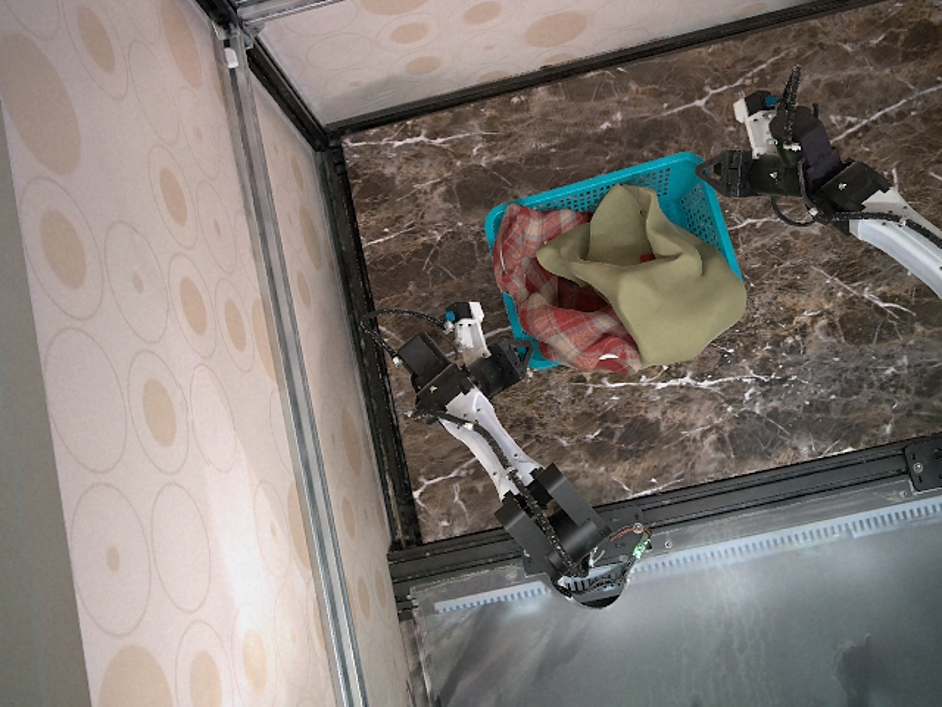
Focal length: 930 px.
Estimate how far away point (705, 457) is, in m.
1.470
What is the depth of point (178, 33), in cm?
106.2
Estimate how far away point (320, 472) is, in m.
1.100
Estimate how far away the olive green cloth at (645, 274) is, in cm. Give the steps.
Actual span: about 27.3 cm
Edge pixels: (591, 217), (709, 341)
Apparent span = sqrt((709 - 591)^2 + (341 - 217)^2) = 171 px
Depth = focal length * actual span / apparent span = 930 * 27.3 / 171 = 148.5 cm
